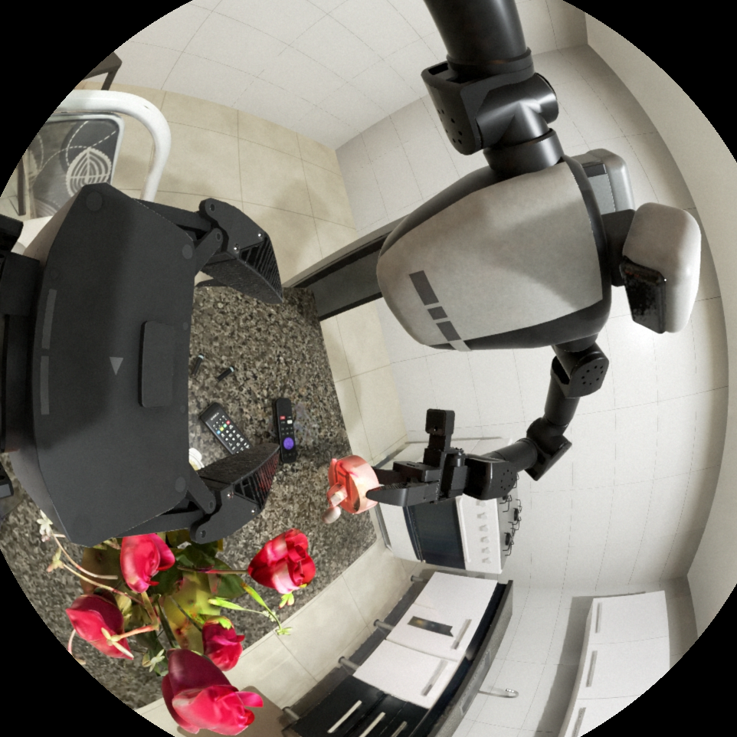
[INFO] more distant: the long black remote at x=228, y=437 or the metal chair at x=158, y=158: long black remote
[INFO] pixel x=259, y=325 camera range (metres): 0.572
[INFO] the red rose bouquet at x=194, y=603 distance to camera (metres): 0.210
[INFO] pixel x=490, y=99 camera distance (metres): 0.185
[INFO] which nearer pixel x=497, y=276 vs pixel x=220, y=439: pixel x=497, y=276
[INFO] pixel x=211, y=424 depth (from camera) (metres): 0.435
